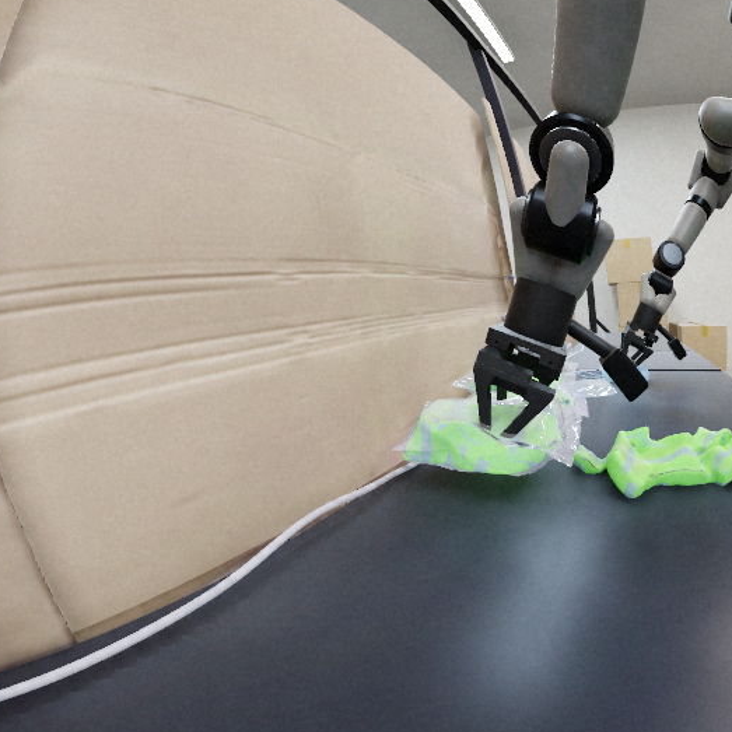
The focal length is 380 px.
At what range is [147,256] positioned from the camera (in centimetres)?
23.0

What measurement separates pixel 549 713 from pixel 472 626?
70 millimetres

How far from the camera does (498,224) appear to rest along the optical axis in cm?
86.1

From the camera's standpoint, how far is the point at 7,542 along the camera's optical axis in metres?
0.122

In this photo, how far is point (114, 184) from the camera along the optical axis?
205 mm

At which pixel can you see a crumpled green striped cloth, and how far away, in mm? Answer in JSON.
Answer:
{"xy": [627, 463], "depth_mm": 269}

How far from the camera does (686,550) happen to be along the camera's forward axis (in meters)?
0.171

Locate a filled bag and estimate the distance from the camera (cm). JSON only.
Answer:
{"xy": [472, 441], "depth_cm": 30.0}

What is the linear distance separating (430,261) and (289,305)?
0.971ft

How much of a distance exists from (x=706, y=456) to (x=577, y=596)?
220mm

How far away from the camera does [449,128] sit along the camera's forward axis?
2.202ft

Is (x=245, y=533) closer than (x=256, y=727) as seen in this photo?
No

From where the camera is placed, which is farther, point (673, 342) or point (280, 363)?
point (673, 342)

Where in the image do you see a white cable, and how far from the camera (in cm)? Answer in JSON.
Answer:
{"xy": [70, 671], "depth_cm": 10.5}

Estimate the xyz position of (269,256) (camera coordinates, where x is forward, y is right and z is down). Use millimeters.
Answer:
(323, -85, -98)

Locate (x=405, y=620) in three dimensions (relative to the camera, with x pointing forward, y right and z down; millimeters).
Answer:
(179, 24, 141)

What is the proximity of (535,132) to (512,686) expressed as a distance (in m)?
0.329

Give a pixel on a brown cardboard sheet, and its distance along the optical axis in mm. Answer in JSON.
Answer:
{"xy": [501, 154], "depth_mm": 769}

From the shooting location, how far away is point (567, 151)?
0.655ft

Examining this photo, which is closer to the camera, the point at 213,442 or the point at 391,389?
the point at 213,442

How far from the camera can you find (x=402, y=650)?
0.512ft
